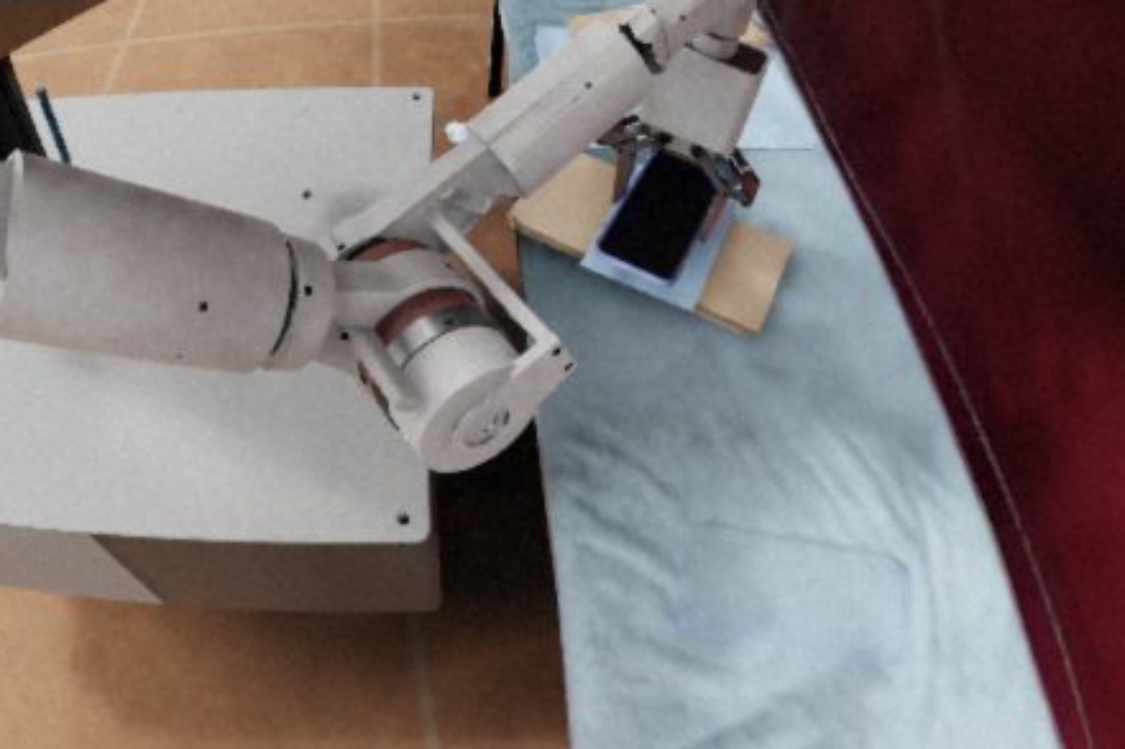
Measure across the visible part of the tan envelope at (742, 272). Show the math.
Real size: about 6.1 cm
Endpoints: (713, 261), (774, 286)
Size in the image = sqrt((774 - 713)^2 + (286 - 261)^2) = 66 px
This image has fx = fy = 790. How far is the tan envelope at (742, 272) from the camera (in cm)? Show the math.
Depth = focal length * real size / size in the image = 790 * 6.1 / 66 = 73.0 cm
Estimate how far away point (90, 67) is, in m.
1.469
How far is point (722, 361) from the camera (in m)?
0.658
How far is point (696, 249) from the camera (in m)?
0.717
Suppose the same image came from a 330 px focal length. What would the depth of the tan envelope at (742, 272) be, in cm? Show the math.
Depth = focal length * real size / size in the image = 330 * 6.1 / 66 = 30.5 cm
